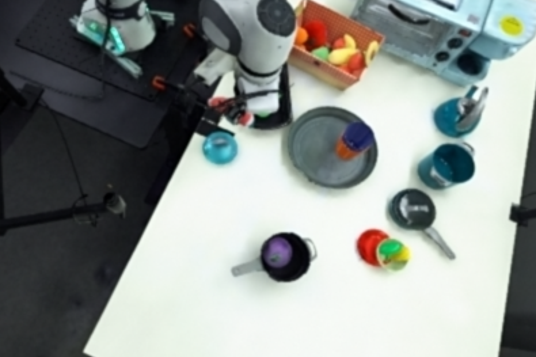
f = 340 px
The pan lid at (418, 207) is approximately 10.9 centimeters in width.
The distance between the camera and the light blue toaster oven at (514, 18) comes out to 90.2 centimeters.
